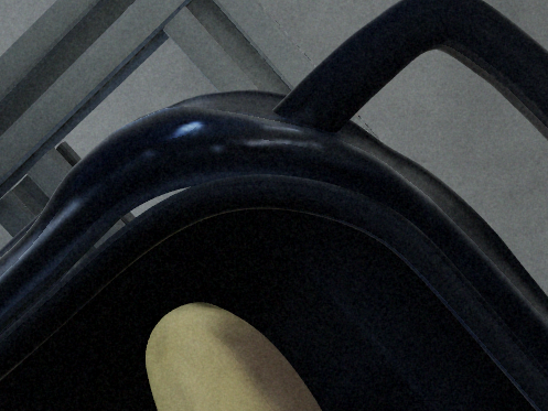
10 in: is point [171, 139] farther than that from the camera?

No.

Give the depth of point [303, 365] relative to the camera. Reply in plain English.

The camera is 6.9 in from point [303, 365].

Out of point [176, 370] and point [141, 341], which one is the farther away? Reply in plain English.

Point [141, 341] lies farther out.

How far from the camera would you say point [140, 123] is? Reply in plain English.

5.9 in, roughly.

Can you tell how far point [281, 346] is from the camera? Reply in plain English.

Around 6.8 in.

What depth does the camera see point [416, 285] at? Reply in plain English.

Depth: 6.7 in.

